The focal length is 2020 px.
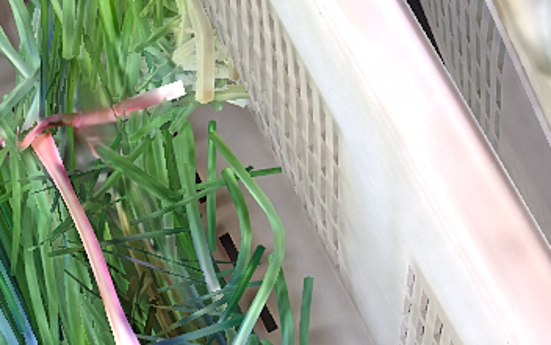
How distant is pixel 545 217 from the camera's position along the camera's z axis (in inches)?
35.05

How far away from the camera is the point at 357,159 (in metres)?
0.756

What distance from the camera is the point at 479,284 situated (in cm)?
64.4

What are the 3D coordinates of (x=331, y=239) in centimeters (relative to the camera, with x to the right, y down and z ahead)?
(2.6, 3.1, 94.3)

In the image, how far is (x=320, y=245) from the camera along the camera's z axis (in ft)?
3.285

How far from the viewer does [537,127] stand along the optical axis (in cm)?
81.7

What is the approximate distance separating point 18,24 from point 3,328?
0.154 meters

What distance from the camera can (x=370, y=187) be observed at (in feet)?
2.492

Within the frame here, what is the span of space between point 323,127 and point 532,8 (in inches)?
6.79

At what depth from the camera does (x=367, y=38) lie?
26.09 inches

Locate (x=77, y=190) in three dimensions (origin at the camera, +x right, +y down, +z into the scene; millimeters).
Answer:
(-96, 9, 981)

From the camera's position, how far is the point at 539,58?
2.129ft

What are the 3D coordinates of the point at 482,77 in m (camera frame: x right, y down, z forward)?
(0.093, -0.042, 0.905)

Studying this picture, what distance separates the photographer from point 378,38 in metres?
0.662

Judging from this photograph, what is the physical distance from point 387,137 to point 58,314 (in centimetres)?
33.4

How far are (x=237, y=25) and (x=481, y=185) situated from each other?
26.6 cm

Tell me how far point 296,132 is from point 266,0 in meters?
0.104
